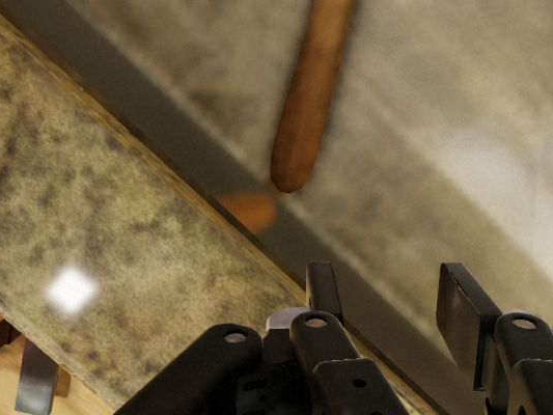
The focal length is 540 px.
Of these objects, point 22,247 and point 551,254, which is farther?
point 551,254

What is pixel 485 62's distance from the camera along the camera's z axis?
35.0 centimetres

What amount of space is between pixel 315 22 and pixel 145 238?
7.62 inches

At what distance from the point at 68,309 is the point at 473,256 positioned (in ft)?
0.873

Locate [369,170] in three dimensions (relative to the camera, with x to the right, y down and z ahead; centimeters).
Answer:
(6.2, -2.5, 36.1)

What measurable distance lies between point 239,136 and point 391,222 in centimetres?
11.8

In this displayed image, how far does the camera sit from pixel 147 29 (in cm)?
34.7

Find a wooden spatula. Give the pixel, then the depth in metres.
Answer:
(288, 166), 0.353 metres

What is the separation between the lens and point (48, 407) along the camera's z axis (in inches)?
42.62

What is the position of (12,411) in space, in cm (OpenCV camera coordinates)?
(-57.2, 44.2, 117.1)

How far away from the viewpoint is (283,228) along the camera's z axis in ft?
0.957

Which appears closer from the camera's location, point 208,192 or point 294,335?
point 294,335

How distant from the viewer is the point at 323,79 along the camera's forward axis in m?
0.342

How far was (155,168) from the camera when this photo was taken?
20.8 centimetres

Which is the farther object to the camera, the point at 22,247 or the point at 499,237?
the point at 499,237

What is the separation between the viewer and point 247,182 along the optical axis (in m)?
0.321

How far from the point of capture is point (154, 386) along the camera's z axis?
0.102 metres

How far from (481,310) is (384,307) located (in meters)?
0.208
